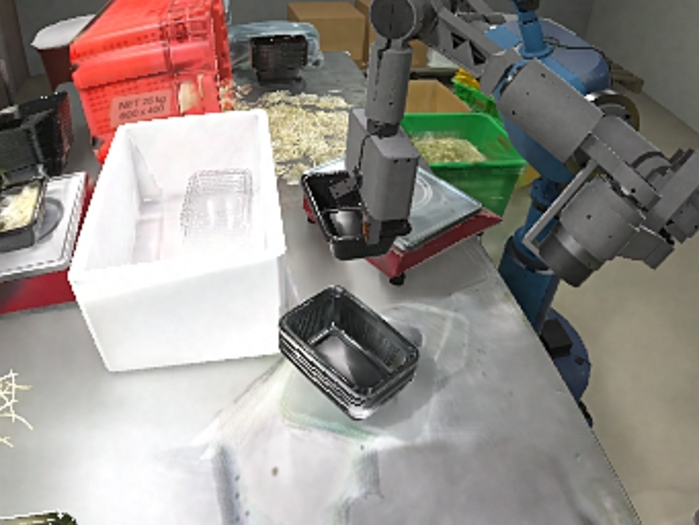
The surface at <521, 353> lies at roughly 84.5 cm from the camera.
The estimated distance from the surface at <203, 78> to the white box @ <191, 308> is 56.9 cm.
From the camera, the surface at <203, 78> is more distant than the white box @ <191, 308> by 33.2 cm.
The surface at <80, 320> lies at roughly 85.6 cm from the camera.
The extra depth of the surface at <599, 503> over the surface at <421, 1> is 11.9 cm.
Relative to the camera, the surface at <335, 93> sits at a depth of 161.8 cm.
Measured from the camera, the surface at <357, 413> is 67.1 cm away.
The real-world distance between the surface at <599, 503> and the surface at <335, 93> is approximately 137.2 cm.
